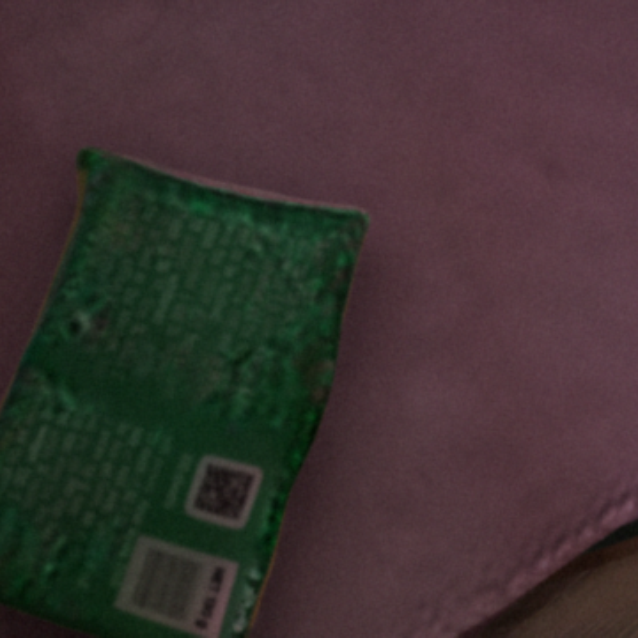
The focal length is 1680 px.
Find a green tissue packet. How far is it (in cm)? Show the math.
Position in the image: (172, 408)
Edges: (80, 632), (231, 184)
Size in the image = √((231 - 80)² + (632 - 184)²) = 473 px
Actual size ≈ 13.8 cm
Distance = focal length · actual size / size in the image = 1680 · 13.8 / 473 = 49.0 cm
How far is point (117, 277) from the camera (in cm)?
48.7
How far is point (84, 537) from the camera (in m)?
0.468
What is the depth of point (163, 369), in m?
0.483
